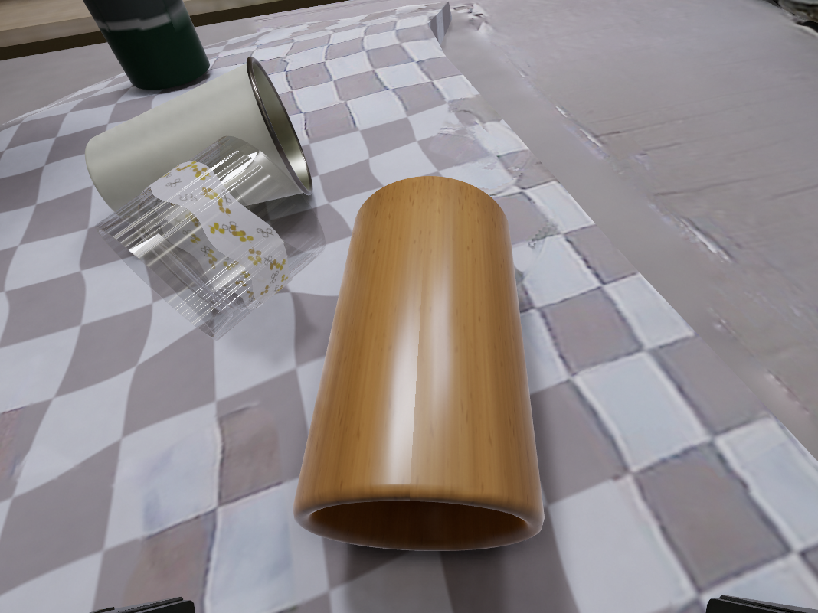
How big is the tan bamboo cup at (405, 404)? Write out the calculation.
Physical size ≈ 13.2 cm
Opposite edges: (379, 189), (423, 550)
Size in the image = sqrt((423 - 379)^2 + (550 - 189)^2) = 364 px
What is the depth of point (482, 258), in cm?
15.4
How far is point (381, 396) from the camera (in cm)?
11.6
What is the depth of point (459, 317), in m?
0.132
